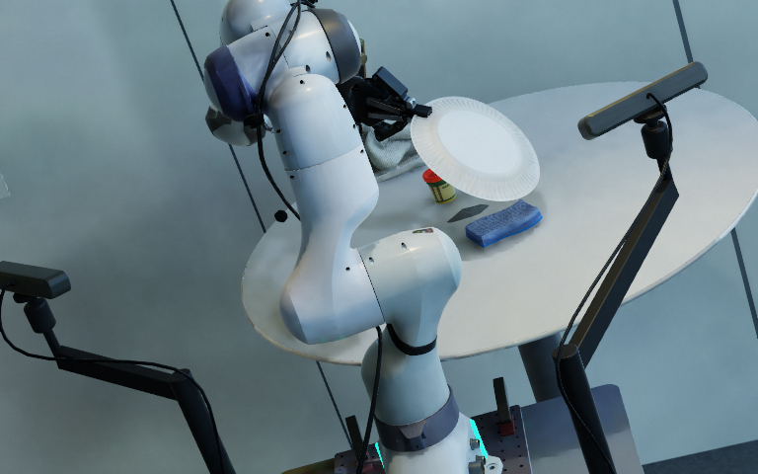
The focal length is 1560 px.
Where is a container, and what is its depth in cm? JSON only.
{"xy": [437, 191], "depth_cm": 269.7}
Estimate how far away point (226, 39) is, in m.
2.208
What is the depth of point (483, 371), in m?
3.604
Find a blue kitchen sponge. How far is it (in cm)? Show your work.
Location: (513, 217)
Opposite edges: (470, 239), (537, 207)
Size in the image = √((537 − 470)² + (239 − 207)²) = 74 px
Real size ≈ 12.2 cm
Distance from the camera = focal length × real size ÷ size in the image = 1560 × 12.2 ÷ 74 = 257.2 cm
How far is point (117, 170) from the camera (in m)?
3.423
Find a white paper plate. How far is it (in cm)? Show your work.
Location: (470, 140)
Opposite edges: (429, 115), (532, 189)
Size in the image = √((532 − 429)² + (189 − 115)²) = 127 px
Real size ≈ 20.3 cm
Distance from the camera = focal length × real size ÷ size in the image = 1560 × 20.3 ÷ 127 = 249.4 cm
